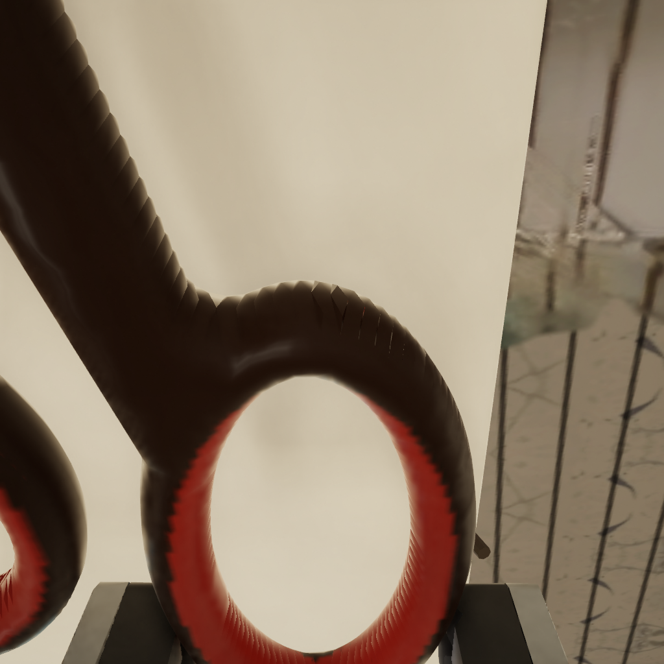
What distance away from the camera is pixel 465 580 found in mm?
91

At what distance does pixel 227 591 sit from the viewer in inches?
3.87

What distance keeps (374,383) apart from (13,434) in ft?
0.123

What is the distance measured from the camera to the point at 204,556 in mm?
85

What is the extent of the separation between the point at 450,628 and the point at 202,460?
5.5 centimetres

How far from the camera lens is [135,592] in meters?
0.104

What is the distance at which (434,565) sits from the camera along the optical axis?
0.285ft

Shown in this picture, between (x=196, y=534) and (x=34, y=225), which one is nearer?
(x=34, y=225)

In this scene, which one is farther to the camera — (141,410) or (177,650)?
(177,650)

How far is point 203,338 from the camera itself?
6.3 cm

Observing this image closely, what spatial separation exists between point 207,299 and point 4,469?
2.8cm

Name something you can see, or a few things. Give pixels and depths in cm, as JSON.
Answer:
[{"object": "scissors", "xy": [99, 264], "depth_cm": 5.5}]

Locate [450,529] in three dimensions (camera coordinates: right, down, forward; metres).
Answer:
(0.014, 0.024, 0.081)

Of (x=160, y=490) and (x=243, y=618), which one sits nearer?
(x=160, y=490)

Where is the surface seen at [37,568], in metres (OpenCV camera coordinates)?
(-0.034, 0.027, 0.079)

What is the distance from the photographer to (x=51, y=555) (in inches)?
3.09

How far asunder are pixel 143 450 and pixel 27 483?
0.045ft

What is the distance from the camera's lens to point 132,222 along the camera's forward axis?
0.055 m
